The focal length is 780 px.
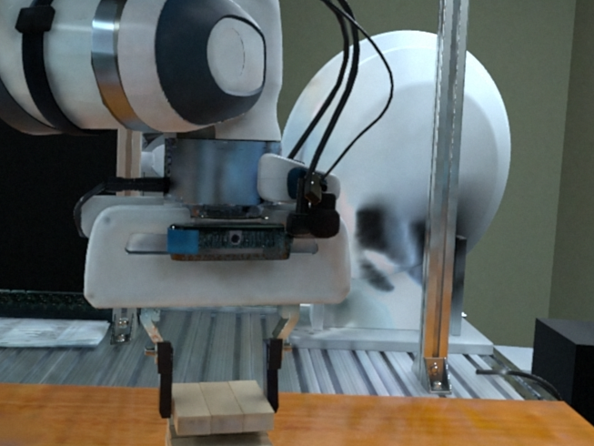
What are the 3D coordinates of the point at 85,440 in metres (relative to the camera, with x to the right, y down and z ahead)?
(-0.196, 0.202, 0.729)

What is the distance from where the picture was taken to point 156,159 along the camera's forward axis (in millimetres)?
1173

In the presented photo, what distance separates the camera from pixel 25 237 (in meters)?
1.889

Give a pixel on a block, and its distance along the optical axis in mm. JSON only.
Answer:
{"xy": [196, 416], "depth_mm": 569}

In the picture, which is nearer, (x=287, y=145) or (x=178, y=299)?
(x=178, y=299)

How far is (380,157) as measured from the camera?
1060 millimetres

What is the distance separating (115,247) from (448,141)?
49.4 cm

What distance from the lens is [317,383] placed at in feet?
3.067

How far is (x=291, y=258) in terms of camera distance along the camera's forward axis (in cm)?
59.3

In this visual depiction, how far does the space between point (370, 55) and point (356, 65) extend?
0.516 metres

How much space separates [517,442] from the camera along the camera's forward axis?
0.776m

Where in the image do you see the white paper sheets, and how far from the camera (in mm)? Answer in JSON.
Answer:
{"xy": [95, 333], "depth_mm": 1066}

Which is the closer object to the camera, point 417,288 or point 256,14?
point 256,14

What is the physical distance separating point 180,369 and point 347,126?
38.3cm

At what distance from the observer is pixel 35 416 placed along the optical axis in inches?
30.76

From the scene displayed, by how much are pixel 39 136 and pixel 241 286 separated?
1428 mm

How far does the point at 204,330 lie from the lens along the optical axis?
115.6 centimetres

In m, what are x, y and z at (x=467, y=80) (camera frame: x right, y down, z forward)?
(0.242, -0.202, 1.110)

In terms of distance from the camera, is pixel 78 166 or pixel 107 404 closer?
pixel 107 404
